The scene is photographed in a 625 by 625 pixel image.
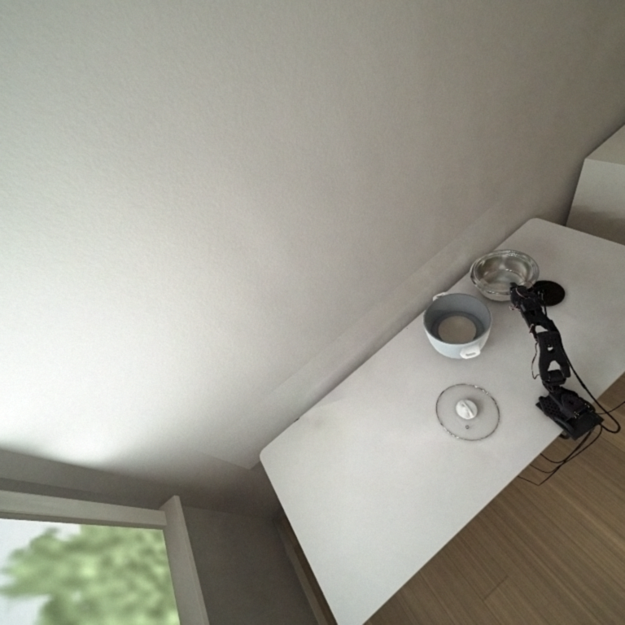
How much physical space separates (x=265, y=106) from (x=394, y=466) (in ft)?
3.56

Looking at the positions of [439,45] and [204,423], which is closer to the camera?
[439,45]

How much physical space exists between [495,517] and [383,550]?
2.738 ft

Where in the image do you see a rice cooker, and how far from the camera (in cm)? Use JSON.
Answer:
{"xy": [469, 316], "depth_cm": 115.4}

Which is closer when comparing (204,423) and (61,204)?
(61,204)

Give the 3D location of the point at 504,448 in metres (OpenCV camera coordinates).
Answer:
(0.592, 0.421, 0.949)

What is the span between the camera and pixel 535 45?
873 mm

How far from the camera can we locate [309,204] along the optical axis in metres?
0.76

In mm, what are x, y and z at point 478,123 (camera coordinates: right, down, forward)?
(495, -563, 915)

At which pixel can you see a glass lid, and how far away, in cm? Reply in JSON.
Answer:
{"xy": [461, 418], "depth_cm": 102.7}

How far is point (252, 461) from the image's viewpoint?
4.170 ft

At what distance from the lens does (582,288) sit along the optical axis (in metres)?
1.13

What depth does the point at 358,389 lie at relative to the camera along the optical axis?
1.25 metres

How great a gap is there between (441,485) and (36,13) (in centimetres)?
132.1

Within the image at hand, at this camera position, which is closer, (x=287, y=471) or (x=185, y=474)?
(x=185, y=474)

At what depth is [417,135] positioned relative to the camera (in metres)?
0.82

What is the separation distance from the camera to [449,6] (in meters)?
0.68

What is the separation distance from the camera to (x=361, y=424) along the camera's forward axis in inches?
45.68

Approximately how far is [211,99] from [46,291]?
0.46 m
